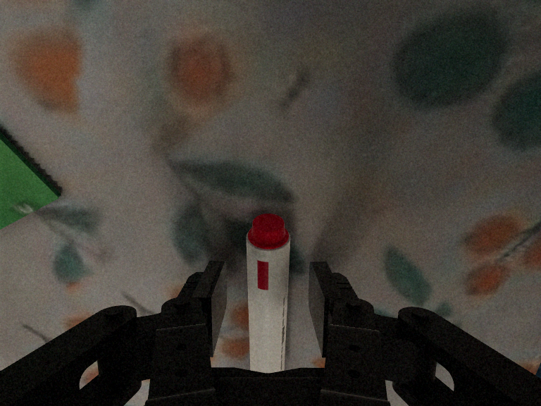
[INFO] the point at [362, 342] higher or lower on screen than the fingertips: Lower
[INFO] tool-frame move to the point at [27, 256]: Left by 107 mm / up by 10 mm / forward by 11 mm
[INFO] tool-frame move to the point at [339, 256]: Right by 32 mm / up by 10 mm / forward by 11 mm
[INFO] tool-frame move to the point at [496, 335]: Right by 120 mm / down by 41 mm / forward by 30 mm
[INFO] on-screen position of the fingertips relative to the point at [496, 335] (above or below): Above
